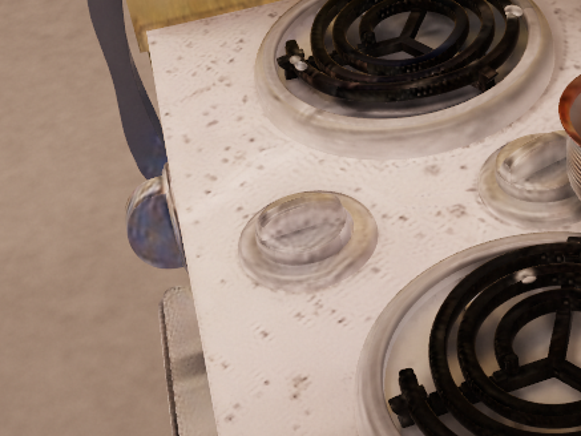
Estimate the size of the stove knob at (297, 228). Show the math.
Real size ≈ 3.5 cm
Edges: (256, 237), (348, 219)
Apparent size = √((348 − 256)² + (237 − 219)²) = 94 px
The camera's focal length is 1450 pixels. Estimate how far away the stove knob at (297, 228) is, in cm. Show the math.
Depth = focal length × real size / apparent size = 1450 × 3.5 / 94 = 54.0 cm
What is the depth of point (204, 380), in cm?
68.3
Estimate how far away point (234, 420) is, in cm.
48.8
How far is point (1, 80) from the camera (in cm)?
178.7
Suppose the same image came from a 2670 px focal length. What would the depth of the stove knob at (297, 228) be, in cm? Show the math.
Depth = focal length × real size / apparent size = 2670 × 3.5 / 94 = 99.4 cm
